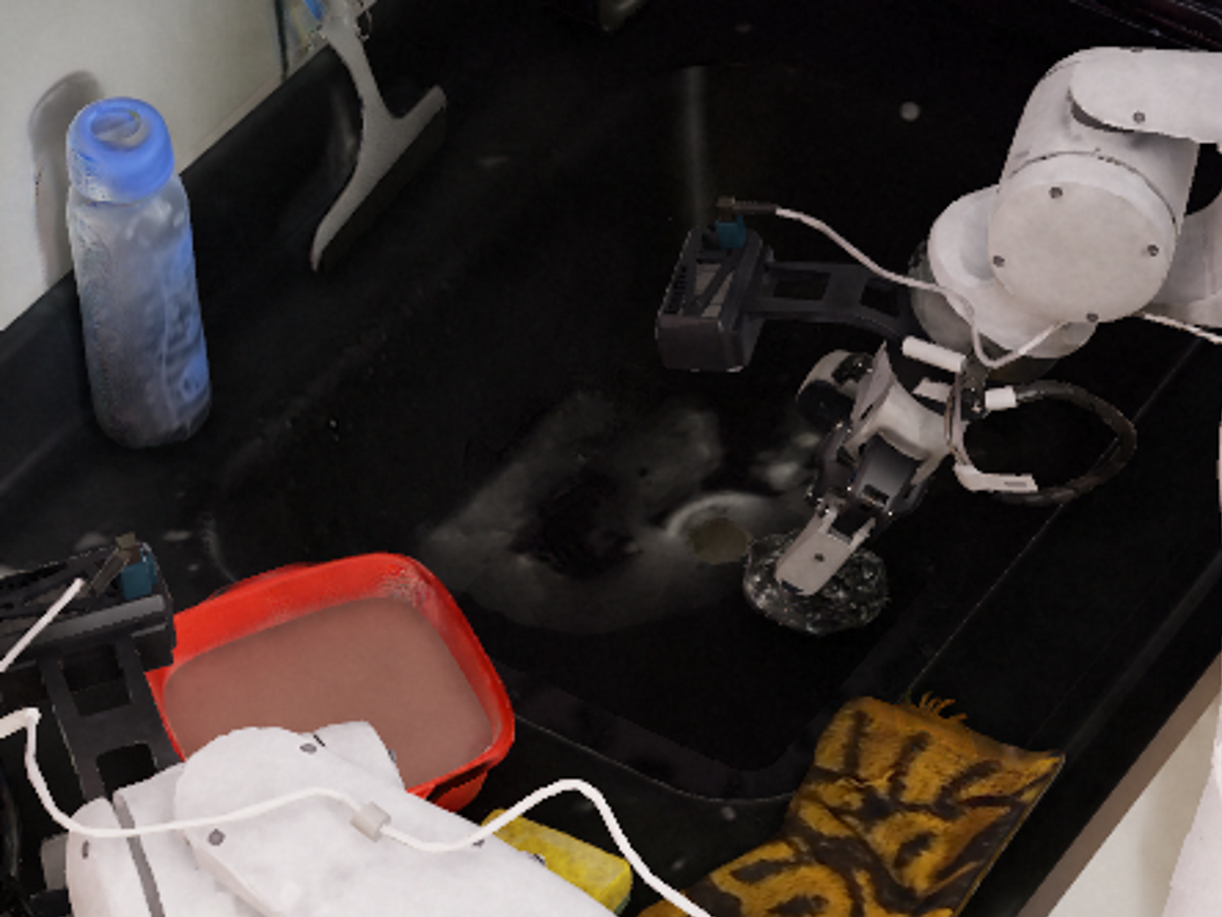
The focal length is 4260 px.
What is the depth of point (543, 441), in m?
2.065
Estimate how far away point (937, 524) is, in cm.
202.3
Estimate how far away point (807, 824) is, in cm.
174.6
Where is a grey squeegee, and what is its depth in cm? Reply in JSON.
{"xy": [400, 161], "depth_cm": 204.4}
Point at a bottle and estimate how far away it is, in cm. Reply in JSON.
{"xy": [147, 301], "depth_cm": 186.3}
